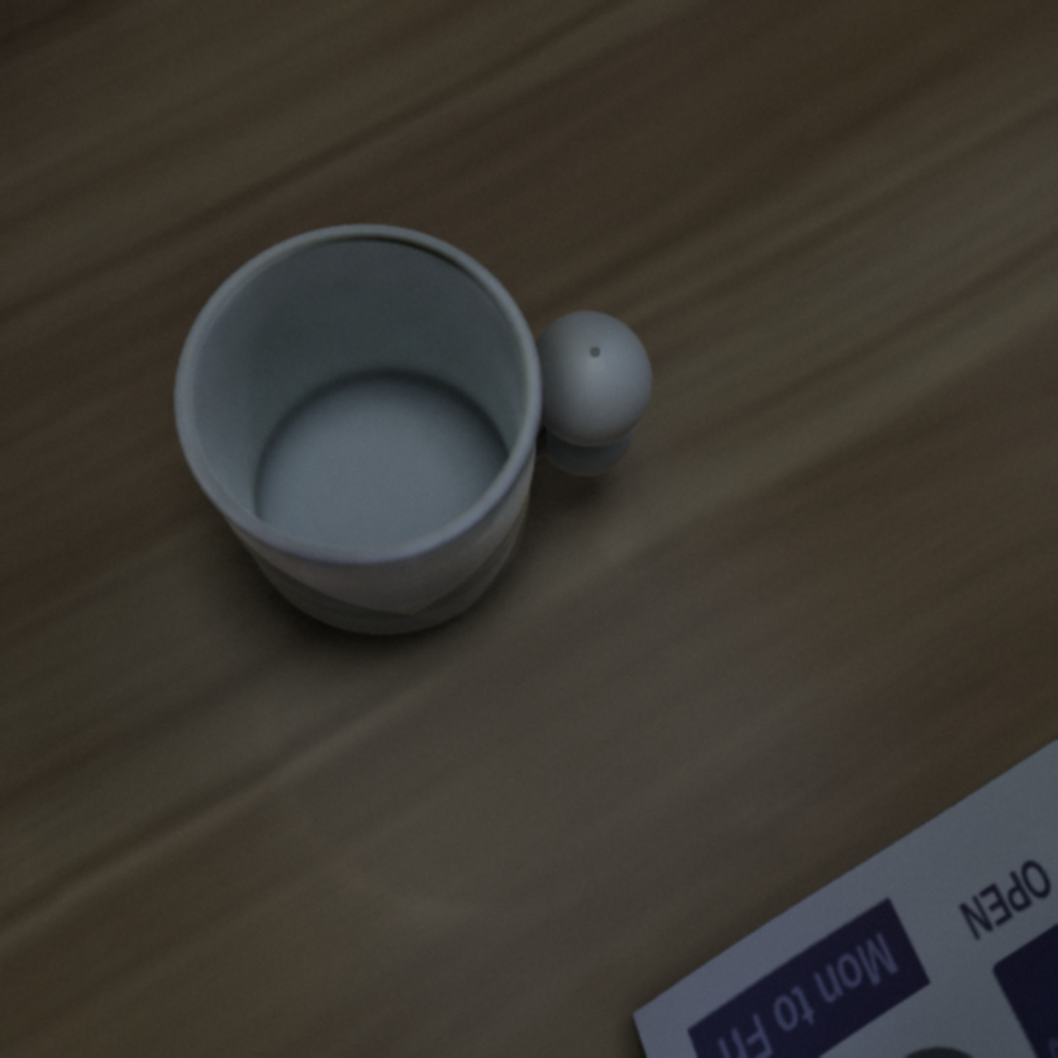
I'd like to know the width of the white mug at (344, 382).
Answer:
0.100m
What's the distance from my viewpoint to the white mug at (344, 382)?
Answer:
0.366m
